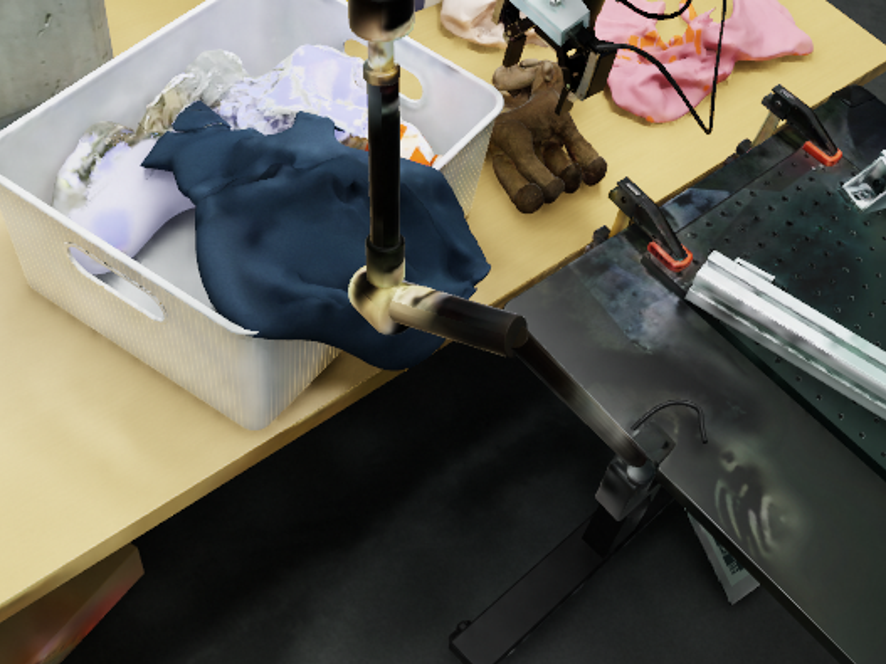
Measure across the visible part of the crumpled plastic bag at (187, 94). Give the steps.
Real span ≈ 11.5 cm
Opposite edges: (143, 129), (236, 57)
Apparent span = √((236 − 143)² + (129 − 57)²) = 118 px
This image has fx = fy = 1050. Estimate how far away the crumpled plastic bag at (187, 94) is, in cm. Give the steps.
Depth = focal length × real span / apparent span = 1050 × 11.5 / 118 = 102.3 cm
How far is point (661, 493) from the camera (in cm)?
175.6
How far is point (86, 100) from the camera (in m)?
0.920
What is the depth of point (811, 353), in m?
0.959
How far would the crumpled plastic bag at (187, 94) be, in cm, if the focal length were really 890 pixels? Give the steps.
Depth = focal length × real span / apparent span = 890 × 11.5 / 118 = 86.7 cm
